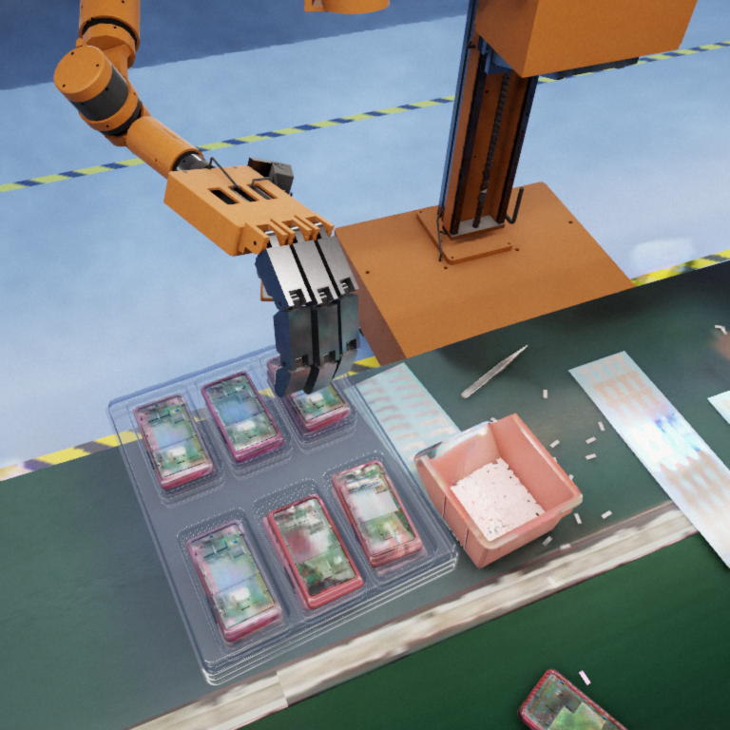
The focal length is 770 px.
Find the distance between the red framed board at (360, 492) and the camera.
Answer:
88.2 centimeters.
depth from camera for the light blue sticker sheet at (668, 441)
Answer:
99.7 centimeters.
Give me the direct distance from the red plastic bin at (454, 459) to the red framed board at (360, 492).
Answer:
13.3 centimeters.
